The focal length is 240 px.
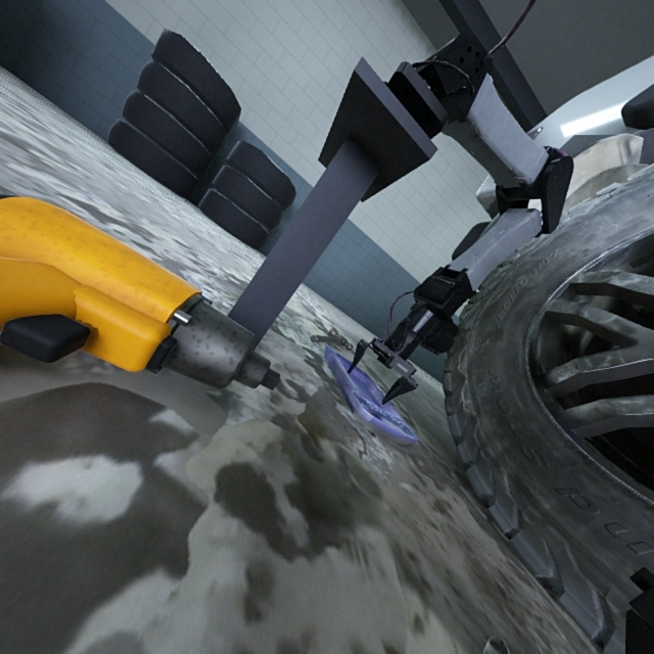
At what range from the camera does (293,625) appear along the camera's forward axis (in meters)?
0.114

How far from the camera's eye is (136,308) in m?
0.157

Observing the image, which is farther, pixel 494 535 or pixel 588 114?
pixel 588 114

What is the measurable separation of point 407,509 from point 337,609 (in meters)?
0.155

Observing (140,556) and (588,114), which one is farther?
(588,114)

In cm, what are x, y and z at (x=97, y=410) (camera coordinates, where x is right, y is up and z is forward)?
(-13.8, -5.0, 14.2)

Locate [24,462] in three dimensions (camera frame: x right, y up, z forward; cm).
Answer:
(-13.3, -6.0, 10.4)

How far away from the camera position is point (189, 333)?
0.574 ft

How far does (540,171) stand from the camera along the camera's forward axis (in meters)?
0.398

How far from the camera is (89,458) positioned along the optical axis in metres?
0.120

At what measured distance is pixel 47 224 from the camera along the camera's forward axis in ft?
0.480

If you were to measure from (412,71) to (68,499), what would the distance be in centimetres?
38.2

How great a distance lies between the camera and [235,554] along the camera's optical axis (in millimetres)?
124

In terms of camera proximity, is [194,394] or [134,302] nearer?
[134,302]

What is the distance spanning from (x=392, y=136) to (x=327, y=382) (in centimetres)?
37.0

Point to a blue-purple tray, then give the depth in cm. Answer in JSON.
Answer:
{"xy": [376, 416], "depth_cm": 37.6}

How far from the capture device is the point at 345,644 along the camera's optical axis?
4.76 inches

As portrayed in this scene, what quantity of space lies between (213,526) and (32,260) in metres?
0.185
